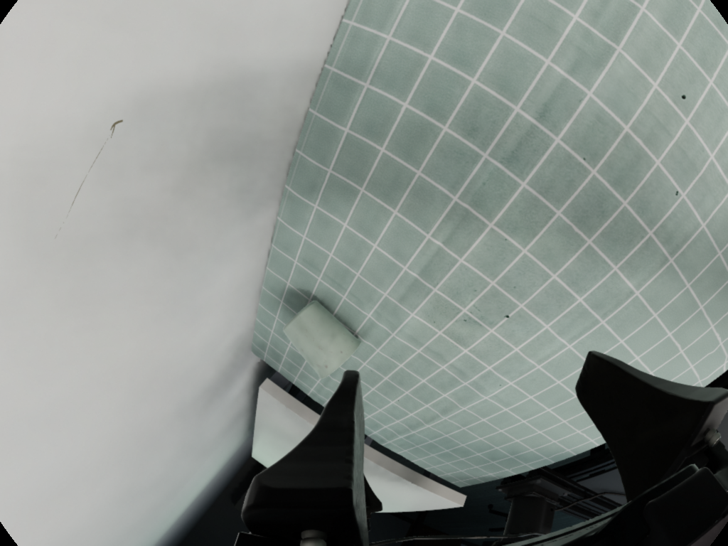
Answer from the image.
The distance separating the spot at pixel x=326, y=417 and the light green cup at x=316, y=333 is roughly 0.287m.
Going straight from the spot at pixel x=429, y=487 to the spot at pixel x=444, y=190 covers 0.698m.
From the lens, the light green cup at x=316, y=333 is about 0.360m away.
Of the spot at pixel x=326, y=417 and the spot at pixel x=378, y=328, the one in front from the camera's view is the spot at pixel x=326, y=417.
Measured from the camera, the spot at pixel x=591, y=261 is 0.217m away.
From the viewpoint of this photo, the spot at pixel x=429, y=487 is 0.604m away.
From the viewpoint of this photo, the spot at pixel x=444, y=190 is 0.252m away.
